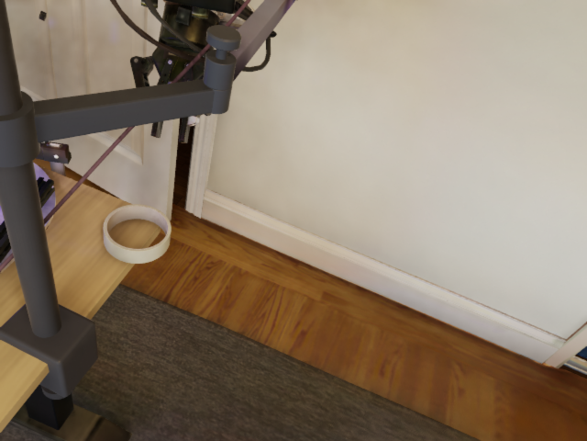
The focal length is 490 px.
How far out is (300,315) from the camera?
157.5cm

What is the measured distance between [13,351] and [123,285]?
3.293 feet

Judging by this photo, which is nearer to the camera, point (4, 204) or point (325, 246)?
point (4, 204)

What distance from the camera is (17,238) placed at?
0.411 m

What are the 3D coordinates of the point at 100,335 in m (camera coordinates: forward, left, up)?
(1.358, 0.539, -0.321)

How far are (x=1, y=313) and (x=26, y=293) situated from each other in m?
0.106

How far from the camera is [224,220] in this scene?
1.742 meters

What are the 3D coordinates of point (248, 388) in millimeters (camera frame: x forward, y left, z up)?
(1353, 126, -466)

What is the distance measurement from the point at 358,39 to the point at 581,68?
1.683 feet

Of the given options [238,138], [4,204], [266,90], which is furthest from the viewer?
[238,138]

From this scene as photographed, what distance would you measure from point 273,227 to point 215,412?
641 millimetres

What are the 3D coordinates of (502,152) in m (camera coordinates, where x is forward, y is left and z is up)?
(1.271, -0.545, 0.179)

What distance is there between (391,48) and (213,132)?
604 mm

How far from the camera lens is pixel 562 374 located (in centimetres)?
166.2

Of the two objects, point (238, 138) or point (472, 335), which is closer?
point (238, 138)

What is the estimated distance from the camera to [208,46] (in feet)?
1.543

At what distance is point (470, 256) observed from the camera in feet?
4.953

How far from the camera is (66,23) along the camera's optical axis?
1.379 m

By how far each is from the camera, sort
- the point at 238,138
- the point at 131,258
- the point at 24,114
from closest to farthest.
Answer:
1. the point at 24,114
2. the point at 131,258
3. the point at 238,138

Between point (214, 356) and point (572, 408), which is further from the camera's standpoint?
point (572, 408)

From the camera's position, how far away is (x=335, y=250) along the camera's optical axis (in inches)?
65.37

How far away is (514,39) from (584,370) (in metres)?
1.220

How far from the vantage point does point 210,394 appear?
1.315 m
